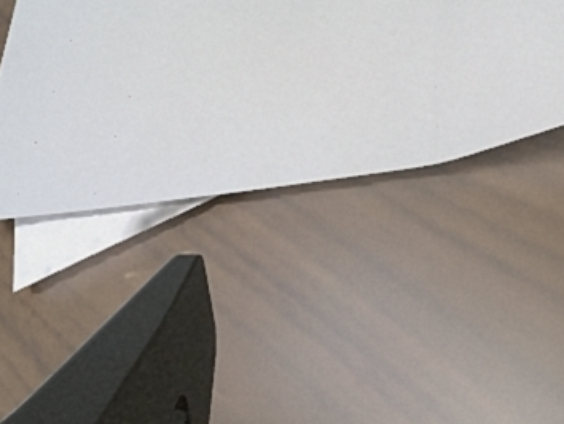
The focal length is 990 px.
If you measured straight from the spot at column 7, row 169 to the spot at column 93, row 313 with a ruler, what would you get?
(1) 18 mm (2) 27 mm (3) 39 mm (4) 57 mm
(4) 57 mm
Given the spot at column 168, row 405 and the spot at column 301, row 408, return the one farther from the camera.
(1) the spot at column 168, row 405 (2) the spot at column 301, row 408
(2) the spot at column 301, row 408
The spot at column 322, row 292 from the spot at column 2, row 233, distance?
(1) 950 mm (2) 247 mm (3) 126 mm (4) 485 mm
(3) 126 mm
